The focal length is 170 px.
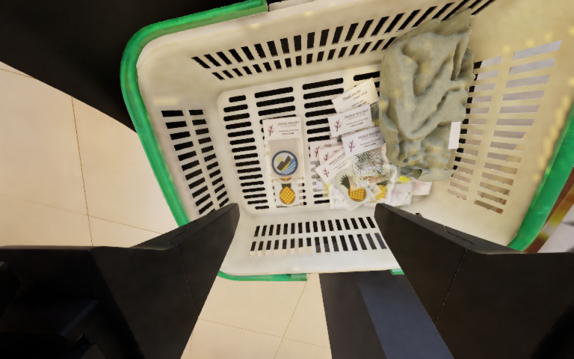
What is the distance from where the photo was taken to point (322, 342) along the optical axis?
1129 mm

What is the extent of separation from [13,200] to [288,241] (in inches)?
58.87

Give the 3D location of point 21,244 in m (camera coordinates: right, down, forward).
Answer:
(-1.484, 0.361, 0.952)

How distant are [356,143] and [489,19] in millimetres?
169

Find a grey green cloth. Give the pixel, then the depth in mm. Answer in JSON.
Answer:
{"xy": [421, 87], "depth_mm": 205}

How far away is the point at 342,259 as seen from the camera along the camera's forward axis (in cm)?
23.6

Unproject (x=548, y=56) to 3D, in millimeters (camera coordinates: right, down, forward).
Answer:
(239, -112, 155)

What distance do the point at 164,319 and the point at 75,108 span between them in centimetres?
110.2

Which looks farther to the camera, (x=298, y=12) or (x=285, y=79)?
(x=285, y=79)

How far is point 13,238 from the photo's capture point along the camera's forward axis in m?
0.94

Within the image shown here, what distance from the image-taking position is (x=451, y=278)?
0.197 feet

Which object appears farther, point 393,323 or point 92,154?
point 92,154

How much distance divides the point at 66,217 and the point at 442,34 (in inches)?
59.89

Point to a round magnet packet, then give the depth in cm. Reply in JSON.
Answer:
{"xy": [285, 161], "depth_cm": 28.4}

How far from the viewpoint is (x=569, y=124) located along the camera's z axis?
148 millimetres

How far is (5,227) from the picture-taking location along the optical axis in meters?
0.92

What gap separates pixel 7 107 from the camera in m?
0.71

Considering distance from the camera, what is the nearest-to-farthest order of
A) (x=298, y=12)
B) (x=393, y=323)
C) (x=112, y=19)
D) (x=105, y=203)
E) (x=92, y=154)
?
1. (x=298, y=12)
2. (x=112, y=19)
3. (x=393, y=323)
4. (x=92, y=154)
5. (x=105, y=203)

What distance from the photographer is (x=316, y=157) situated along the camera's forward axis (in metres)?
0.29
